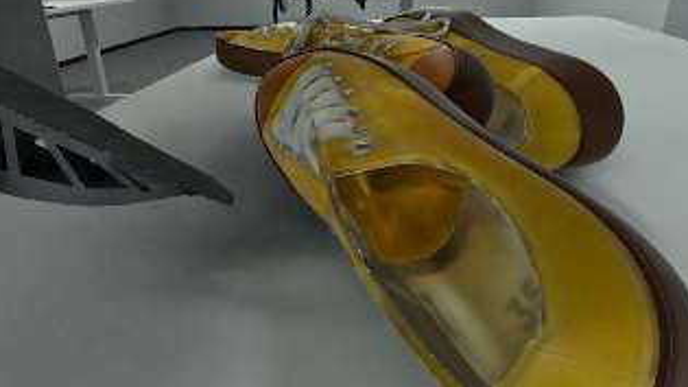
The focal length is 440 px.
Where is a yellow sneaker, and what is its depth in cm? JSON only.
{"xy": [422, 178], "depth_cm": 14.2}
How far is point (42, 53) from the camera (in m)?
0.439
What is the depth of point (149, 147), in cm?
14.3
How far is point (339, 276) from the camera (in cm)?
19.1
